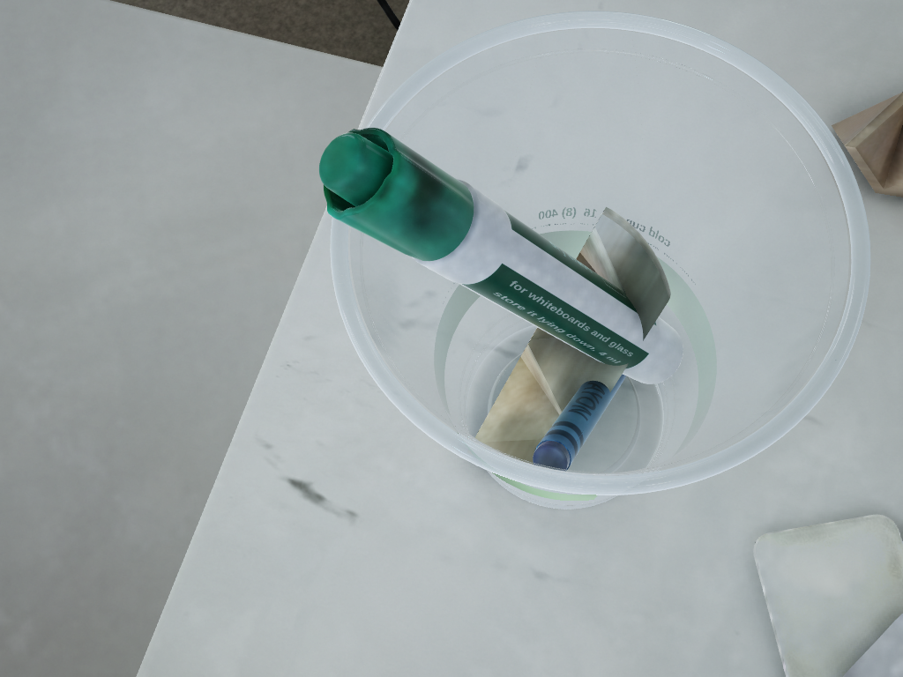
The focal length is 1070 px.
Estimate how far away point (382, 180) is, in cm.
17.8
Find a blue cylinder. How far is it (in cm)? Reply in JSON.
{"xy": [563, 431], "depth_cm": 22.5}
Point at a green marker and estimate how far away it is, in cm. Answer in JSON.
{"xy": [497, 245], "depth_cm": 19.9}
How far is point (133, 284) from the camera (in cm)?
54.9
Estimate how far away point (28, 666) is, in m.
0.484
